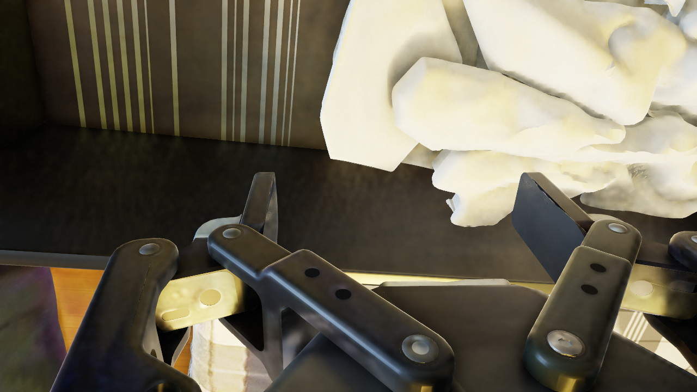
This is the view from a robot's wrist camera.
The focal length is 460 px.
> Test item: indicate whether the surface at (48, 152) is located left or right of the gripper.
a: right
b: left
b
> What's the planar correction from the current tool axis to the surface at (216, 5)?
a: left by 0.092 metres, then down by 0.048 metres
b: right by 0.092 metres, then up by 0.048 metres
c: left by 0.092 metres, then up by 0.048 metres
d: right by 0.092 metres, then down by 0.048 metres
c
> Relative to the gripper's current aim, how far over and up or down is the surface at (333, 29)?
a: left by 0.014 metres, then down by 0.032 metres
b: left by 0.014 metres, then up by 0.032 metres
b
